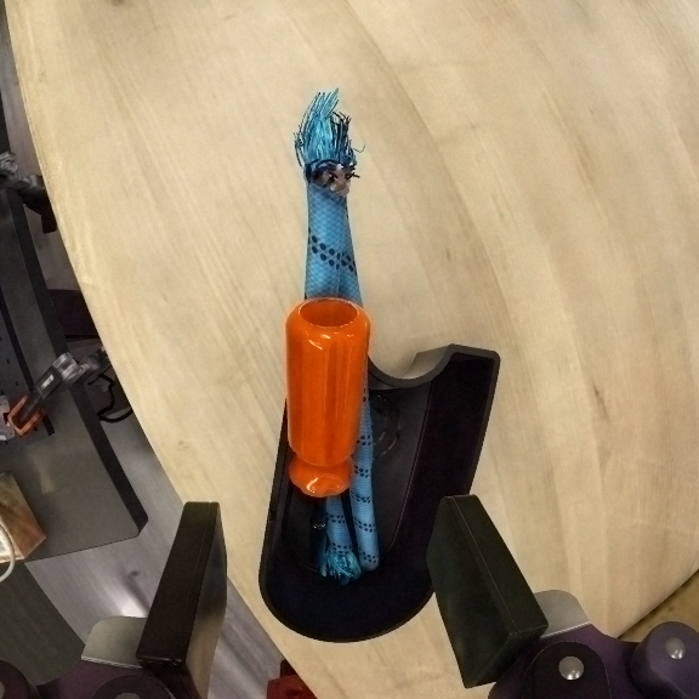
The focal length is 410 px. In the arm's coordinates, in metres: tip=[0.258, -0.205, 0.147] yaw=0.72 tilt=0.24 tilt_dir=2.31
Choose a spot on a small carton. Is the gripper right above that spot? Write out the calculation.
Small carton: at (1, 492)
Going straight down, the gripper lands at: (315, 435)
Offset right in the picture ~ -0.332 m
Offset up in the picture ~ -0.145 m
Picture right, in the arm's axes = (cos(yaw), sin(yaw)) = (cos(0.72), sin(0.72)) = (0.752, 0.659)
Picture up, in the arm's axes = (-sin(yaw), cos(yaw)) = (-0.659, 0.752)
Move = offset right * picture right + offset up * picture up = -0.332 * (0.752, 0.659) + (-0.145) * (-0.659, 0.752) = (-0.154, -0.328) m
Goal = tip + move = (0.258, -0.205) + (-0.154, -0.328) = (0.104, -0.533) m
Length of the move = sqrt((-0.154)**2 + (-0.328)**2) = 0.362 m
Lined up (within 0.02 m)? 0.362 >= 0.02, so no
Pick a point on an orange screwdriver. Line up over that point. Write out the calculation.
Orange screwdriver: at (319, 348)
Going straight down, the gripper lands at: (315, 435)
Offset right in the picture ~ 0.000 m
Offset up in the picture ~ 0.035 m
Picture right, in the arm's axes = (cos(yaw), sin(yaw)) = (cos(0.72), sin(0.72)) = (0.752, 0.659)
Picture up, in the arm's axes = (-sin(yaw), cos(yaw)) = (-0.659, 0.752)
Move = offset right * picture right + offset up * picture up = 0.000 * (0.752, 0.659) + 0.035 * (-0.659, 0.752) = (-0.023, 0.026) m
Goal = tip + move = (0.258, -0.205) + (-0.023, 0.026) = (0.235, -0.179) m
Length of the move = sqrt((-0.023)**2 + 0.026**2) = 0.035 m
Lined up to begin with (within 0.02 m)? 0.035 >= 0.02, so no
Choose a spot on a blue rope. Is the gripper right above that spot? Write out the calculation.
Blue rope: at (323, 262)
Going straight down, the gripper lands at: (315, 435)
Offset right in the picture ~ 0.002 m
Offset up in the picture ~ 0.063 m
Picture right, in the arm's axes = (cos(yaw), sin(yaw)) = (cos(0.72), sin(0.72)) = (0.752, 0.659)
Picture up, in the arm's axes = (-sin(yaw), cos(yaw)) = (-0.659, 0.752)
Move = offset right * picture right + offset up * picture up = 0.002 * (0.752, 0.659) + 0.063 * (-0.659, 0.752) = (-0.040, 0.049) m
Goal = tip + move = (0.258, -0.205) + (-0.040, 0.049) = (0.218, -0.156) m
Length of the move = sqrt((-0.040)**2 + 0.049**2) = 0.063 m
Lined up (within 0.02 m)? 0.063 >= 0.02, so no
